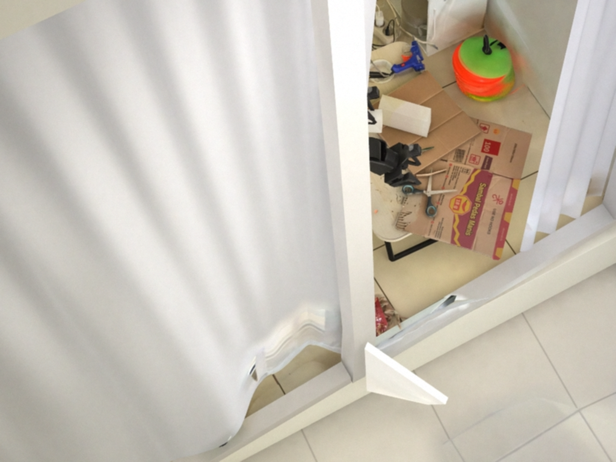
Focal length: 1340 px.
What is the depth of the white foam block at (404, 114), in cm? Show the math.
Physical size ≈ 8.7 cm
Opposite edges: (400, 129), (408, 101)
Size in pixels = √((408 - 400)² + (129 - 101)²) = 29 px
Depth = focal length · physical size / size in pixels = 1340 · 8.7 / 29 = 402.0 cm
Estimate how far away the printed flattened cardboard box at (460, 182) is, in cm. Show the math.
Physical size ≈ 28.3 cm
Opposite edges: (419, 171), (516, 197)
Size in pixels = √((516 - 419)² + (197 - 171)²) = 100 px
Depth = focal length · physical size / size in pixels = 1340 · 28.3 / 100 = 379.2 cm
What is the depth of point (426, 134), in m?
3.88
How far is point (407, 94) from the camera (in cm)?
396.3
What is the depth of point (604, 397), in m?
4.01
